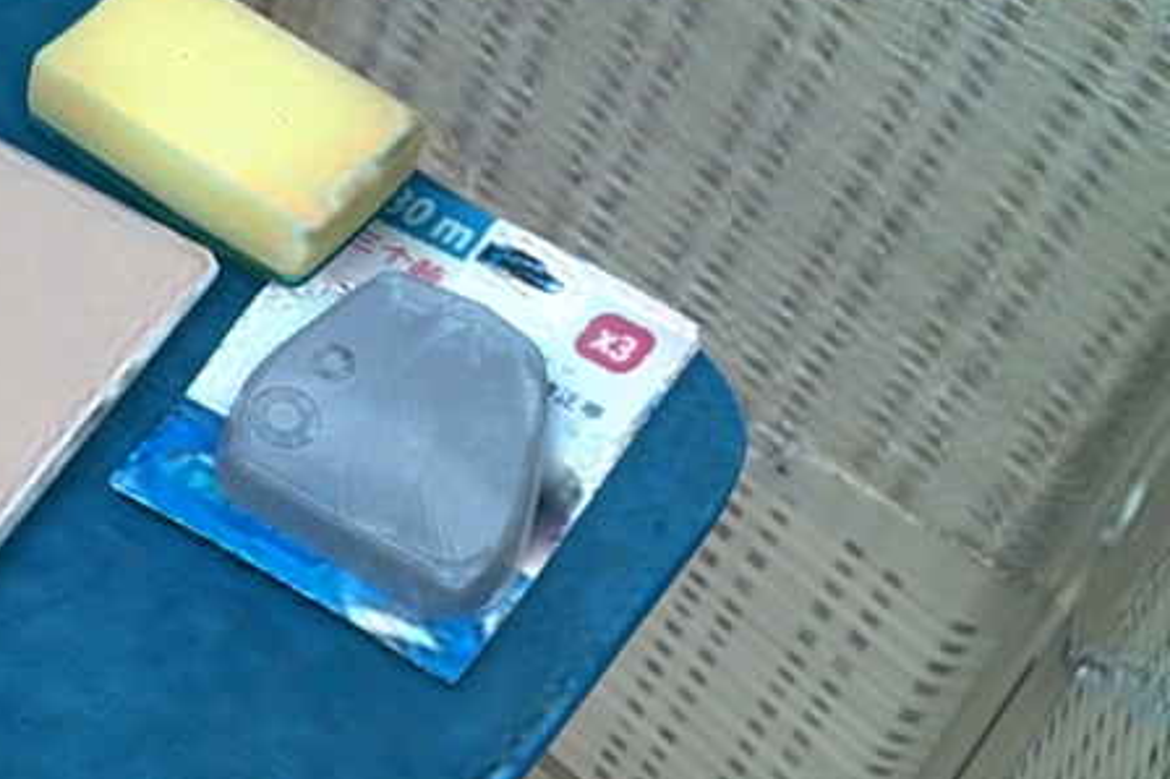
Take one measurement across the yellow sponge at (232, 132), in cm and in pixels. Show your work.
True size ≈ 11.7 cm
Edge pixels: (68, 31), (374, 219)
Size in pixels = √((374 − 68)² + (219 − 31)²) = 359 px
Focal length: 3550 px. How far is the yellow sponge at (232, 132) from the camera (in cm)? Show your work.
Distance from the camera = focal length × true size ÷ size in pixels = 3550 × 11.7 ÷ 359 = 115.7 cm
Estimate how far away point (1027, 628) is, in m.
1.611
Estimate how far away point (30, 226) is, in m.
1.138
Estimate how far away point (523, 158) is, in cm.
166.5
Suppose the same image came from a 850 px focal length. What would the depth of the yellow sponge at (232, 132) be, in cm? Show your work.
Distance from the camera = focal length × true size ÷ size in pixels = 850 × 11.7 ÷ 359 = 27.7 cm
